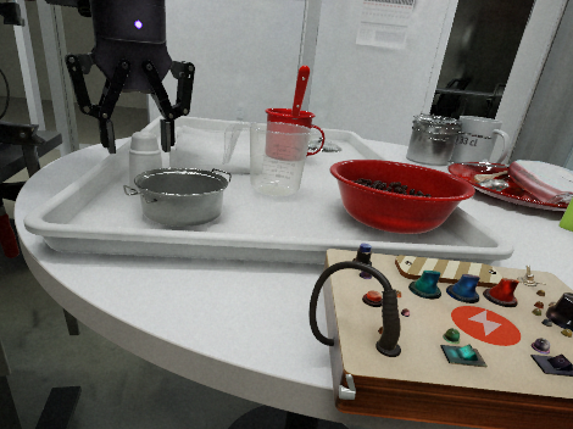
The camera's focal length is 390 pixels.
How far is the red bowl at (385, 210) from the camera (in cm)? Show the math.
True size ≈ 12.6 cm
Edges: (339, 189), (457, 206)
Apparent size = √((457 − 339)² + (206 − 189)²) = 119 px
Depth = focal length × true size ÷ apparent size = 390 × 12.6 ÷ 119 = 41.3 cm
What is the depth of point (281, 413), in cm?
108.9
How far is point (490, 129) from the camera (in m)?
0.773
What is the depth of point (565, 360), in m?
0.217
